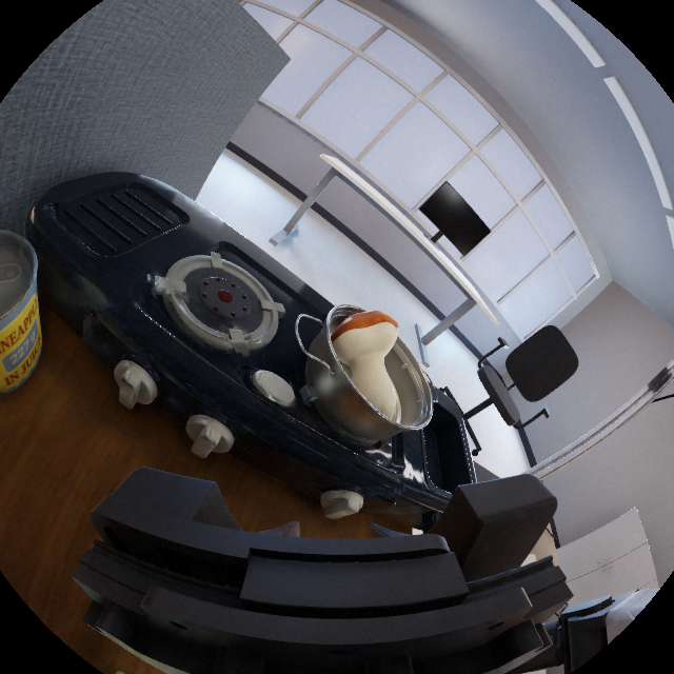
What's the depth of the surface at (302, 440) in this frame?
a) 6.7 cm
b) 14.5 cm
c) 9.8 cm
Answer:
b) 14.5 cm
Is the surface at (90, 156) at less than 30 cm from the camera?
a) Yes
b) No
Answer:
a) Yes
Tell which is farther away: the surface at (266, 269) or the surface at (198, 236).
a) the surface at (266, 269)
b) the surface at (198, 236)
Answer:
a) the surface at (266, 269)
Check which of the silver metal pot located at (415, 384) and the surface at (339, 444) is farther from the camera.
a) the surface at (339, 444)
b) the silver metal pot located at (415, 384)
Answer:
b) the silver metal pot located at (415, 384)
